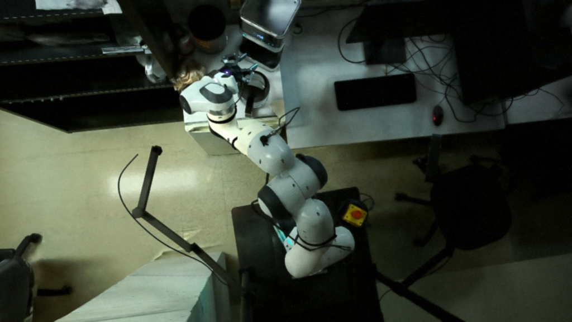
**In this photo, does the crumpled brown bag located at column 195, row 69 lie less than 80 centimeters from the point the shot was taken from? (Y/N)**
N.

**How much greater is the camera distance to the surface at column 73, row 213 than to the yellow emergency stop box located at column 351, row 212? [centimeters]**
76 centimeters.

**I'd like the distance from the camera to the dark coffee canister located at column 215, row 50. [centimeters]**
162 centimeters.

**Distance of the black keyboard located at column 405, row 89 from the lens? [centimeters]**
187 centimeters.

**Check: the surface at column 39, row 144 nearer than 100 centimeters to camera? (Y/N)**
N.

